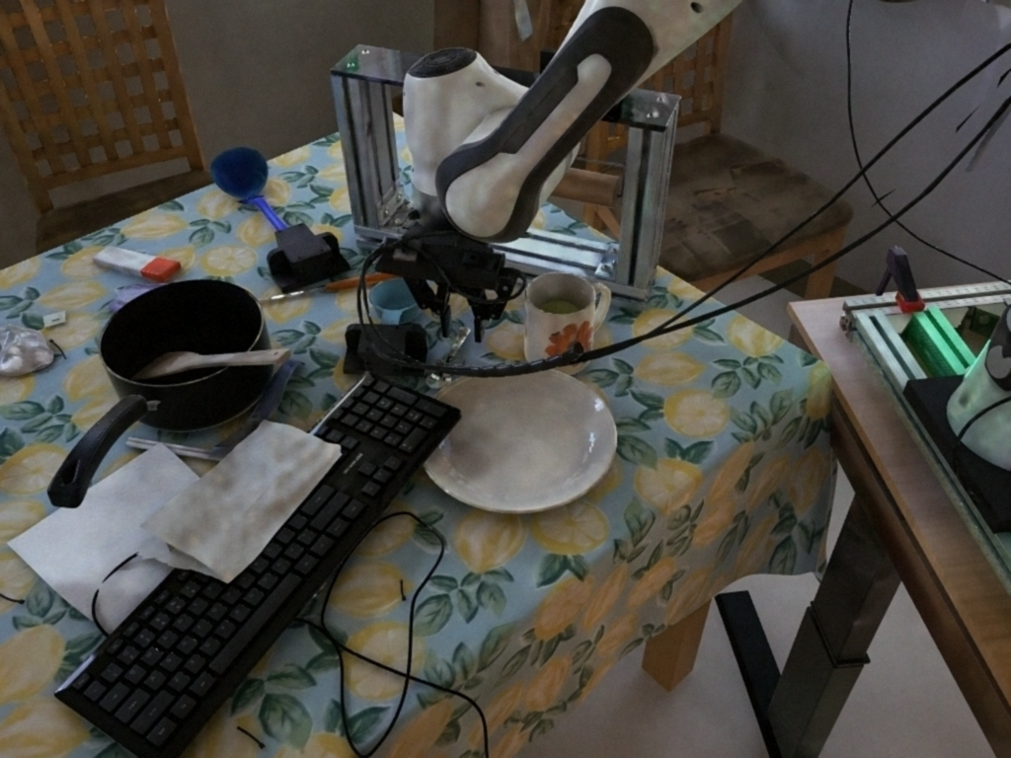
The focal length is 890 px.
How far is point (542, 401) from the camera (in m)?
1.040
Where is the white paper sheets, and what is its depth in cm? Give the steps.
Position in the image: (259, 505)
Opposite edges: (170, 566), (317, 437)
Size in the image = sqrt((317 - 170)^2 + (566 - 437)^2) = 196 px
Real size: about 19.3 cm
Distance = focal length * real size / size in the image = 890 * 19.3 / 196 = 87.6 cm
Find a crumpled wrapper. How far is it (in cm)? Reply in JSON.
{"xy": [36, 351], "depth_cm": 111.0}
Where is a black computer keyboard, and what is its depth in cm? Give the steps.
Position in the image: (203, 654)
Opposite edges: (106, 735), (432, 397)
Size in the image = sqrt((432 - 106)^2 + (735 - 397)^2) = 470 px
Real size: about 44.5 cm
Distance = focal length * real size / size in the image = 890 * 44.5 / 470 = 84.3 cm
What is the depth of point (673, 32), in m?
0.701
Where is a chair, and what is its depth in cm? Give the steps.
Position in the image: (59, 233)
Opposite edges: (3, 133), (184, 83)
Size in the image = sqrt((184 - 3)^2 + (133 - 83)^2) = 188 px
Real size: about 37.1 cm
Distance = focal length * real size / size in the image = 890 * 37.1 / 188 = 175.6 cm
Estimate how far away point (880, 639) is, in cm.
166.0
